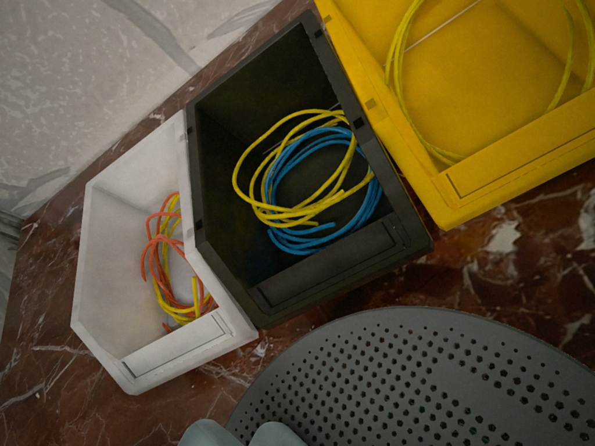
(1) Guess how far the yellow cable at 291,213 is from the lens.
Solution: ~9.7 inches
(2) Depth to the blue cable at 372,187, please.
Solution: ~10.9 inches
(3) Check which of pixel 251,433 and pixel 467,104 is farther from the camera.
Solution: pixel 467,104
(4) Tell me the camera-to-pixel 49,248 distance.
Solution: ~21.2 inches
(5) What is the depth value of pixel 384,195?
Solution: ~11.3 inches
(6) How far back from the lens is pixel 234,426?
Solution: ~8.0 inches
